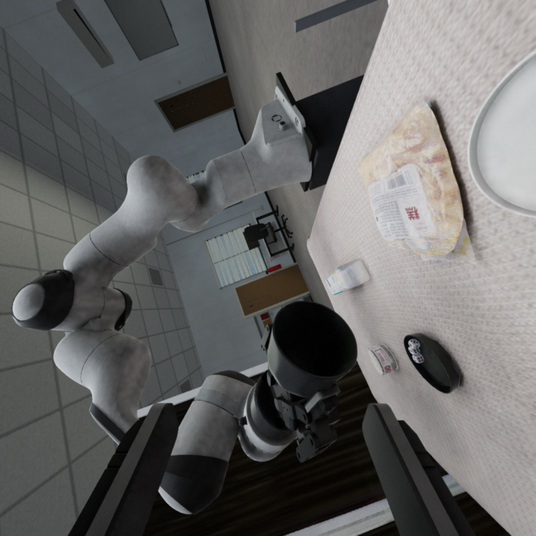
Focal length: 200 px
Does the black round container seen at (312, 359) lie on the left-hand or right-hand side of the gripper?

Right

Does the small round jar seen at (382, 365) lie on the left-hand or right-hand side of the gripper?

Right

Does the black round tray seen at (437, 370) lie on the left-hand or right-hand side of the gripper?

Right

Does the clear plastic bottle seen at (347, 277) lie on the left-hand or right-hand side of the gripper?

Right

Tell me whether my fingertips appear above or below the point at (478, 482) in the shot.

Above

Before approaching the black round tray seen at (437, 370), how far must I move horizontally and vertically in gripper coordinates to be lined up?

0.244 m right; 0.157 m down

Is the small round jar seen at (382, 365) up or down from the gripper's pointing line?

Down

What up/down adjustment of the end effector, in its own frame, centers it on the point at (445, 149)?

0.120 m up

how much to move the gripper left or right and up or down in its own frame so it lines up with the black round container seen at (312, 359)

0.048 m right; 0.088 m down

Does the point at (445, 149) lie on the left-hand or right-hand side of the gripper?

Right

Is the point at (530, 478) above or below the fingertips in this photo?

Below

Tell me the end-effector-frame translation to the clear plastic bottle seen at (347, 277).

0.156 m right; 0.081 m down; 0.298 m forward

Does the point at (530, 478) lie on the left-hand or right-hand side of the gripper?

Right

